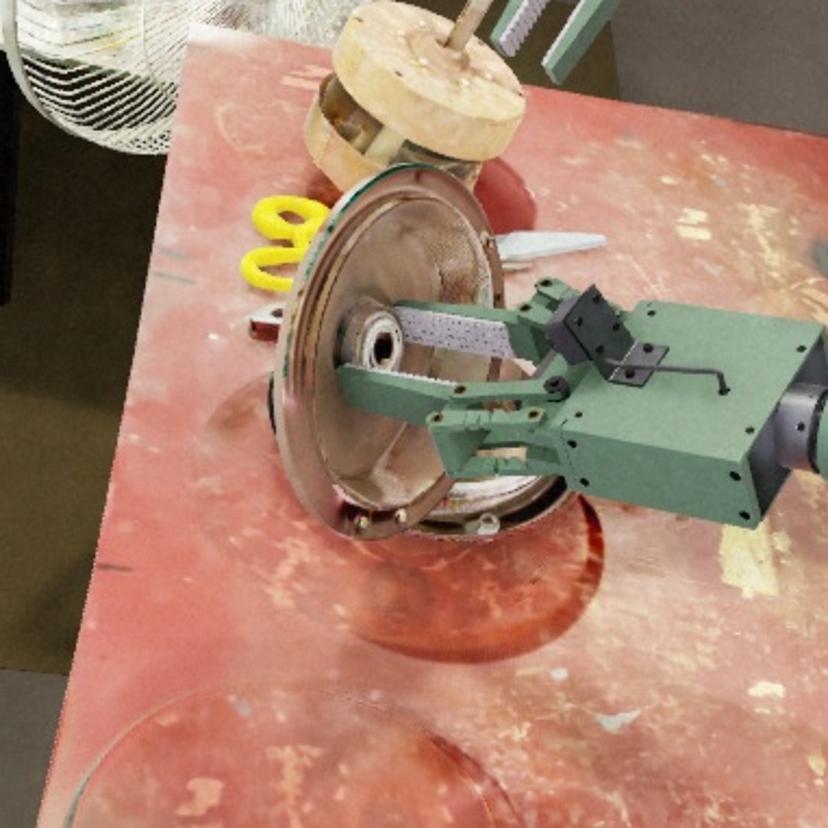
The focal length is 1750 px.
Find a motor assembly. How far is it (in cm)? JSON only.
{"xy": [429, 88], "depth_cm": 113.4}
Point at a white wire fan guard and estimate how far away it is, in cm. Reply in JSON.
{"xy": [246, 11], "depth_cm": 149.3}
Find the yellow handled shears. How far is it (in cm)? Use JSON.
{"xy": [300, 233], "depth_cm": 114.7}
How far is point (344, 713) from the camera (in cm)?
88.7
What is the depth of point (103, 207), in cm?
229.4
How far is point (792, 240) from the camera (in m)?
1.297
